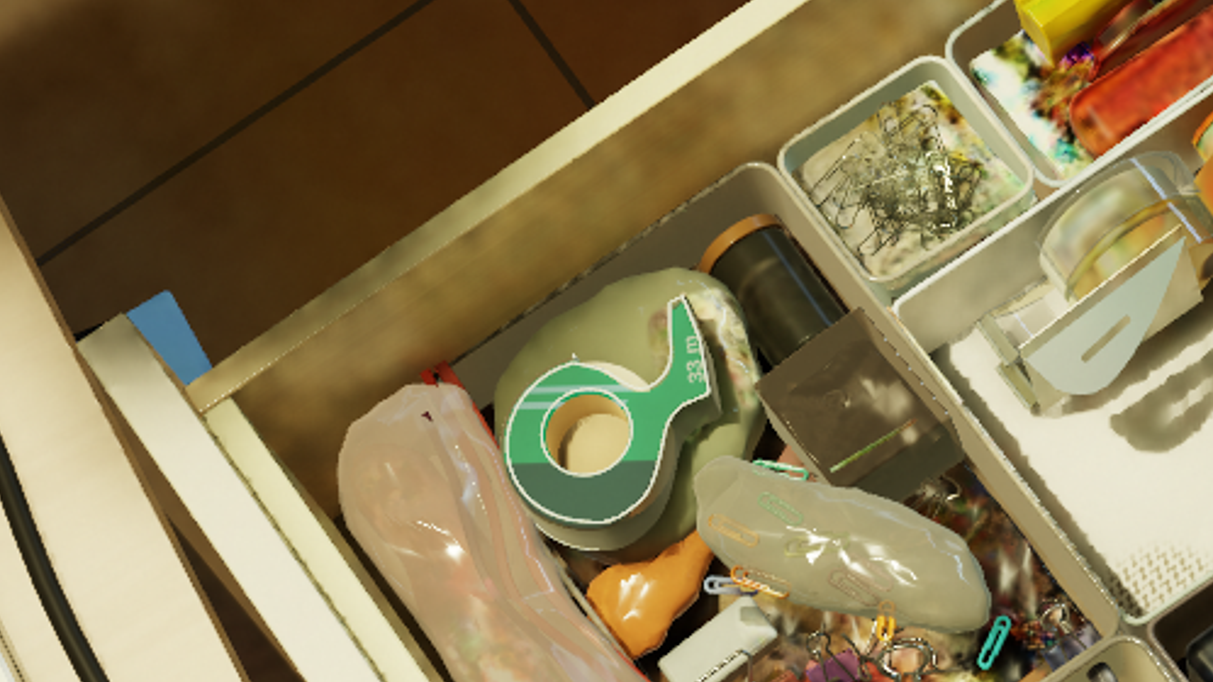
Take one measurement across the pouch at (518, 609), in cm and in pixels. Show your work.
Physical size ~ 5.0 cm
Endpoints: (443, 660), (562, 580)
Size in pixels = sqrt((562 - 443)**2 + (660 - 580)**2) = 143 px
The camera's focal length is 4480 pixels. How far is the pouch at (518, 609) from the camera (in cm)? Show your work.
Depth = focal length * physical size / size in pixels = 4480 * 5.0 / 143 = 156.6 cm
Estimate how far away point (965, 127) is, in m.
1.627
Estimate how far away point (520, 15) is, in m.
2.499
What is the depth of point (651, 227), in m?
1.608
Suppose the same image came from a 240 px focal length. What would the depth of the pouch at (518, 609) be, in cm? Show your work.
Depth = focal length * physical size / size in pixels = 240 * 5.0 / 143 = 8.4 cm
